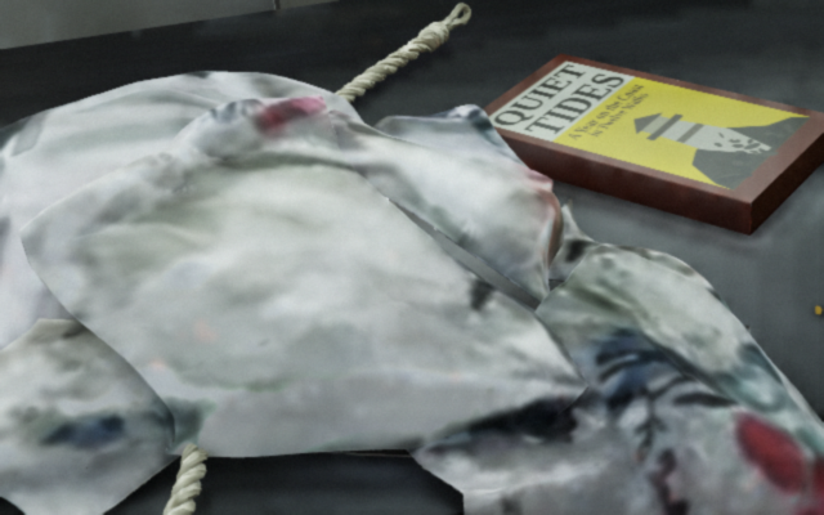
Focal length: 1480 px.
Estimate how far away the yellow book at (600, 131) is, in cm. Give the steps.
Real size ≈ 18.8 cm
Opposite edges: (486, 106), (807, 178)
Size in pixels = √((807 - 486)² + (178 - 106)²) = 329 px
Depth = focal length · real size / size in pixels = 1480 · 18.8 / 329 = 84.6 cm
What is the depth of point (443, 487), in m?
0.623
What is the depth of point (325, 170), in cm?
71.3
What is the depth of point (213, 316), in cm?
63.9
